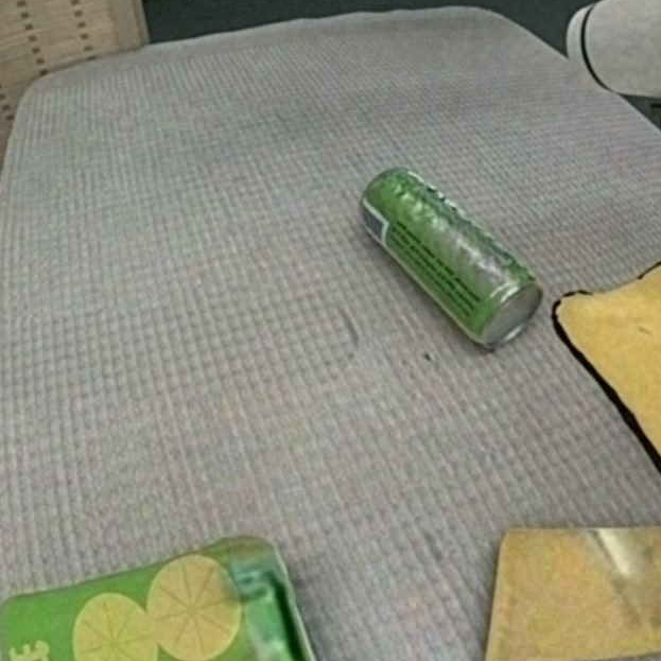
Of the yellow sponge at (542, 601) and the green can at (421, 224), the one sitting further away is the green can.
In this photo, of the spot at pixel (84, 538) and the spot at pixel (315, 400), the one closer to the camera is the spot at pixel (84, 538).
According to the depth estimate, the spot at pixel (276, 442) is 327 millimeters from the camera.
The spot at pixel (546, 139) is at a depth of 529 millimeters.
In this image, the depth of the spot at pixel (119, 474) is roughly 312 millimeters.
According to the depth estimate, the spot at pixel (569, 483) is 307 millimeters from the camera.
